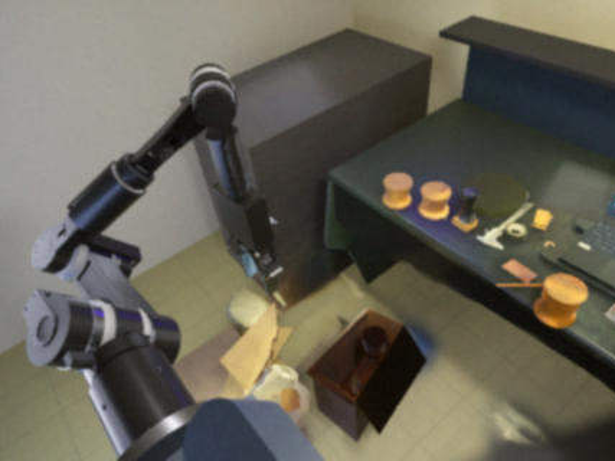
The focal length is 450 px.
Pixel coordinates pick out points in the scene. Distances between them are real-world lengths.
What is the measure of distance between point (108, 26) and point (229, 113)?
1.358 m

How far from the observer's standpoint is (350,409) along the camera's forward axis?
1.481 metres

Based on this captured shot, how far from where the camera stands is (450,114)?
1763mm

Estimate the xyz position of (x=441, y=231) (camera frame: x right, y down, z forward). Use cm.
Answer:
(39.0, 0.2, 131.9)

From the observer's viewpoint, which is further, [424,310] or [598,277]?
[424,310]

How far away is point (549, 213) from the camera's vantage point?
4.272 feet

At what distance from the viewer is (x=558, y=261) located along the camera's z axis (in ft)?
3.855

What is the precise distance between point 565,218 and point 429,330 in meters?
0.817

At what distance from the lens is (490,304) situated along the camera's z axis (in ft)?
4.053

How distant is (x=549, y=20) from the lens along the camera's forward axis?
160.3cm

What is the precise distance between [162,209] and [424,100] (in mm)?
1332

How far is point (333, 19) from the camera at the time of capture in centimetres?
228.6

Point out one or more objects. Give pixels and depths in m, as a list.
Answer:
- dark laptop stand [568,234]: 1.239 m
- caliper [497,231]: 1.291 m

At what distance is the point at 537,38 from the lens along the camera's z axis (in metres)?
1.441

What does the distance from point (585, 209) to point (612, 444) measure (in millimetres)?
871

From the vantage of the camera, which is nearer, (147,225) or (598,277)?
(598,277)

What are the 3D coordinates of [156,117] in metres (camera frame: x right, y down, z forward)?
(-0.662, -0.494, 1.955)

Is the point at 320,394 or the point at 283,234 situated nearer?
the point at 320,394
